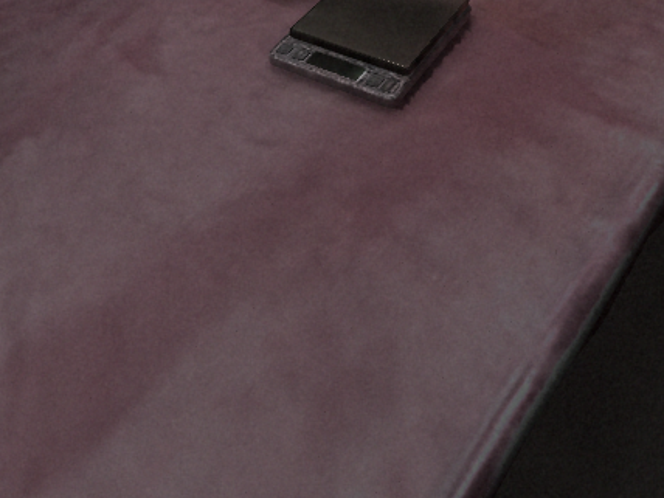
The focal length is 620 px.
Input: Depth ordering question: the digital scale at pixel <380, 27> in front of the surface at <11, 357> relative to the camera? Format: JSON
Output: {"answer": false}
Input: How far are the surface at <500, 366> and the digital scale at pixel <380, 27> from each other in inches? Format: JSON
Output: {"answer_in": 10.3}
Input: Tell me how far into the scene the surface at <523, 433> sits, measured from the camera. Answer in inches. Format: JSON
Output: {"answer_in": 11.6}
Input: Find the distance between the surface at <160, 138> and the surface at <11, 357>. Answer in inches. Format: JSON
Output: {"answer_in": 6.7}
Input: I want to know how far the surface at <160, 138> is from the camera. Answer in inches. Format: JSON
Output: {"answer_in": 15.8}
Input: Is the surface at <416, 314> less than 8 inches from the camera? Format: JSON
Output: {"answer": false}
